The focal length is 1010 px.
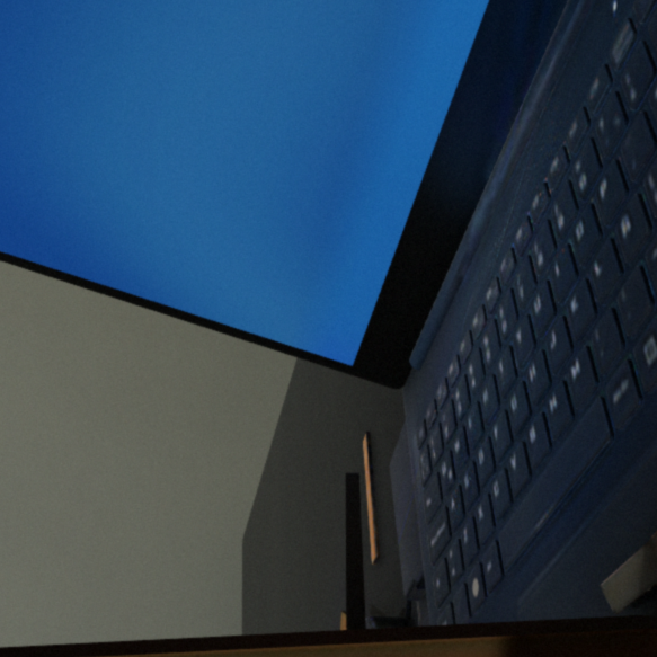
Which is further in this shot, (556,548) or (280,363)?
(280,363)

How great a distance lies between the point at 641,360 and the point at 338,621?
53.2cm

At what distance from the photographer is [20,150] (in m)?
0.438

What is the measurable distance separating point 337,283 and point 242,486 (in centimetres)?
106.0

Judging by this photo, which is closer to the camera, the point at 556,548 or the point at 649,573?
the point at 649,573

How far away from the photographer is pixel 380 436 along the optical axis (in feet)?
2.211

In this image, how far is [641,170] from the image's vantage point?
27.7cm

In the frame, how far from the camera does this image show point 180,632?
132.2cm

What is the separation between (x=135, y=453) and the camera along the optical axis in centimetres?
147.4

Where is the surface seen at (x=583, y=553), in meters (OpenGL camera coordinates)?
(0.073, -0.065, -0.294)

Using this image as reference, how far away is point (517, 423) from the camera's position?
0.348m

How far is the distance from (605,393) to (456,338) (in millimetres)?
139

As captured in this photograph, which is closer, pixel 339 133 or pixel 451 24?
pixel 451 24

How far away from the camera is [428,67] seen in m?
0.357

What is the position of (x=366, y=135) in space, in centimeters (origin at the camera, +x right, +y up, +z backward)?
(1.5, 7.4, -38.7)

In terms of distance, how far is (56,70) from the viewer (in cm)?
39.9

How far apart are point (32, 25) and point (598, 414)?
256 mm

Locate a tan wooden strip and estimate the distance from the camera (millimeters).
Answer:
[372,495], 672 millimeters
